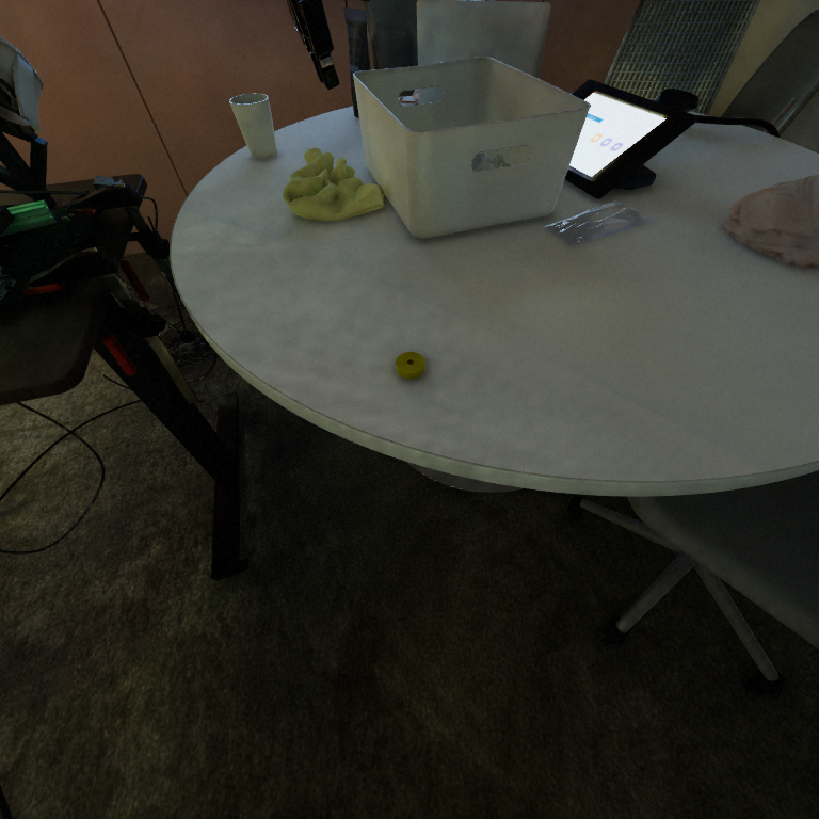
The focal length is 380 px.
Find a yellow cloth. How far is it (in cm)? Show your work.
Location: (348, 198)
Edge pixels: (291, 175), (380, 208)
Size in the image = √((380 - 291)² + (208 - 175)²) = 95 px
Real size ≈ 17.3 cm
Distance = focal length · real size / size in the image = 380 · 17.3 / 95 = 69.2 cm
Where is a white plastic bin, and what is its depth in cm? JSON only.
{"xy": [445, 182], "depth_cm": 57.4}
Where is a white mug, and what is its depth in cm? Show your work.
Location: (252, 109)
Edge pixels: (240, 129), (272, 123)
Size in the image = √((272 - 240)² + (129 - 123)²) = 33 px
Real size ≈ 7.3 cm
Distance = focal length · real size / size in the image = 380 · 7.3 / 33 = 84.1 cm
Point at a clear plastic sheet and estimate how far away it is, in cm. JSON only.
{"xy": [601, 218], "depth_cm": 67.2}
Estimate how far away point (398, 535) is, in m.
1.063
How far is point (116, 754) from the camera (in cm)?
79.4
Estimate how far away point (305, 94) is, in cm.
171.2
